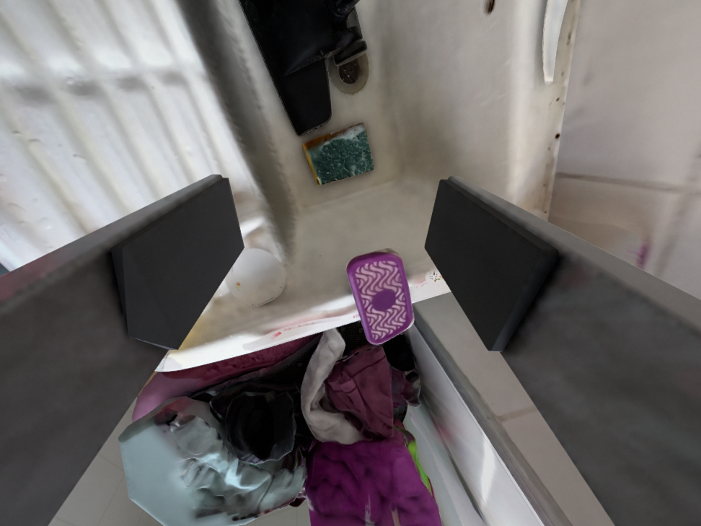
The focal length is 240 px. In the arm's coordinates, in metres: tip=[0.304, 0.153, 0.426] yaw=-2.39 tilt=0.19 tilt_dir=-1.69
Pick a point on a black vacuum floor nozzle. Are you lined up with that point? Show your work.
Black vacuum floor nozzle: pixel (294, 14)
Spot straight below the gripper: (305, 159)
Error right in the picture ≈ -0.007 m
Error up in the picture ≈ 0.182 m
Picture right, in the arm's axes = (cos(yaw), sin(yaw)) = (cos(-2.39), sin(-2.39)) = (-0.731, -0.683)
Picture up, in the arm's axes = (-sin(yaw), cos(yaw)) = (0.683, -0.731)
Move = error right × picture right + error up × picture up = -0.007 × (-0.731, -0.683) + 0.182 × (0.683, -0.731) = (0.129, -0.128) m
New position = tip + move = (0.304, 0.153) + (0.129, -0.128) = (0.433, 0.025) m
Length of the move = √(0.129² + (-0.128)²) = 0.182 m
Lined up (within 0.02 m)? 0.182 ≥ 0.02, so no
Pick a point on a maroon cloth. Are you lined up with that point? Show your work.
Maroon cloth: pixel (363, 405)
Spot straight below the gripper: (305, 159)
Error right in the picture ≈ 0.072 m
Error up in the picture ≈ -0.370 m
Picture right, in the arm's axes = (cos(yaw), sin(yaw)) = (cos(-2.39), sin(-2.39)) = (-0.731, -0.683)
Picture up, in the arm's axes = (-sin(yaw), cos(yaw)) = (0.683, -0.731)
Move = error right × picture right + error up × picture up = 0.072 × (-0.731, -0.683) + (-0.370) × (0.683, -0.731) = (-0.305, 0.221) m
New position = tip + move = (0.304, 0.153) + (-0.305, 0.221) = (-0.001, 0.374) m
Length of the move = √((-0.305)² + 0.221²) = 0.377 m
Lined up (within 0.02 m)? 0.377 ≥ 0.02, so no
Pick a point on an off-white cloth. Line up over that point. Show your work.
Off-white cloth: pixel (320, 431)
Spot straight below the gripper: (305, 159)
Error right in the picture ≈ -0.001 m
Error up in the picture ≈ -0.419 m
Picture right, in the arm's axes = (cos(yaw), sin(yaw)) = (cos(-2.39), sin(-2.39)) = (-0.731, -0.683)
Picture up, in the arm's axes = (-sin(yaw), cos(yaw)) = (0.683, -0.731)
Move = error right × picture right + error up × picture up = -0.001 × (-0.731, -0.683) + (-0.419) × (0.683, -0.731) = (-0.285, 0.307) m
New position = tip + move = (0.304, 0.153) + (-0.285, 0.307) = (0.019, 0.460) m
Length of the move = √((-0.285)² + 0.307²) = 0.419 m
Lined up to begin with (within 0.02 m)? 0.419 ≥ 0.02, so no
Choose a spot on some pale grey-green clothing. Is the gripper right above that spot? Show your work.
Pale grey-green clothing: pixel (177, 435)
Spot straight below the gripper: (305, 159)
Error right in the picture ≈ -0.198 m
Error up in the picture ≈ -0.335 m
Picture right, in the arm's axes = (cos(yaw), sin(yaw)) = (cos(-2.39), sin(-2.39)) = (-0.731, -0.683)
Picture up, in the arm's axes = (-sin(yaw), cos(yaw)) = (0.683, -0.731)
Move = error right × picture right + error up × picture up = -0.198 × (-0.731, -0.683) + (-0.335) × (0.683, -0.731) = (-0.084, 0.380) m
New position = tip + move = (0.304, 0.153) + (-0.084, 0.380) = (0.220, 0.533) m
Length of the move = √((-0.084)² + 0.380²) = 0.389 m
Lined up (within 0.02 m)? 0.389 ≥ 0.02, so no
